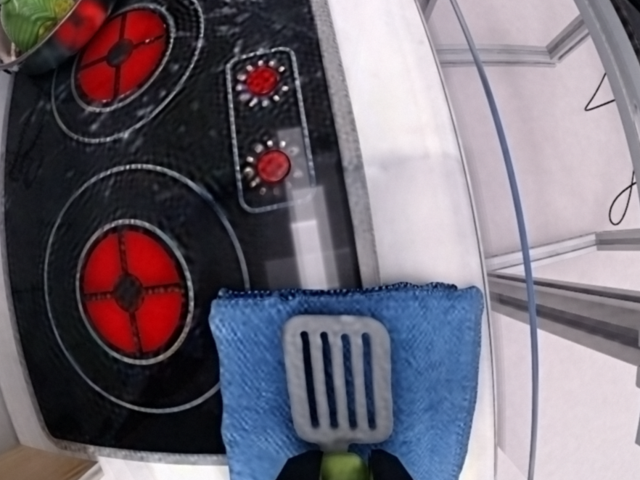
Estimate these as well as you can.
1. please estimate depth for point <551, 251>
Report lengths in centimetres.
61.6
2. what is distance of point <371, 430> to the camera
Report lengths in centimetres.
10.1
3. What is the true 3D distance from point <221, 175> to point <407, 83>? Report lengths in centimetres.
8.4
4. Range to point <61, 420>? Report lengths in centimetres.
12.9
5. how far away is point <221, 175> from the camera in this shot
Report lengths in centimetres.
12.8
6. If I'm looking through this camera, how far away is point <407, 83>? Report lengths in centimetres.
13.1
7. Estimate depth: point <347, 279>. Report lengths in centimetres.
12.6
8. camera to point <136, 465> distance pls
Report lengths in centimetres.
13.2
